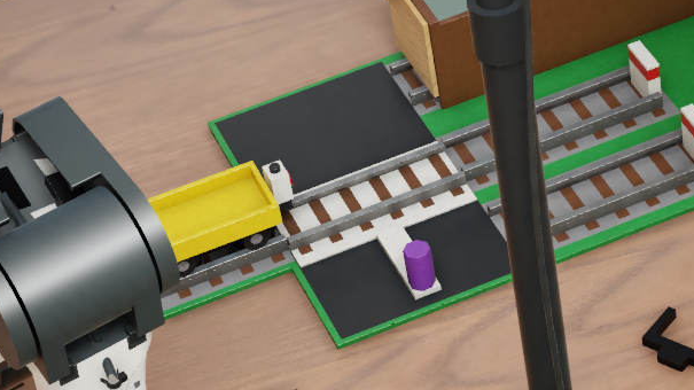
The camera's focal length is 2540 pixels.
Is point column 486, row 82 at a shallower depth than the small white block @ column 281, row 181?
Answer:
yes
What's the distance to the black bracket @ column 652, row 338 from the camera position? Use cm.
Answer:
~171 cm
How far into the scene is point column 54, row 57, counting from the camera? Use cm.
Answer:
~205 cm
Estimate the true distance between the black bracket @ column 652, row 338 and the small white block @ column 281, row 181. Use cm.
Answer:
~29 cm
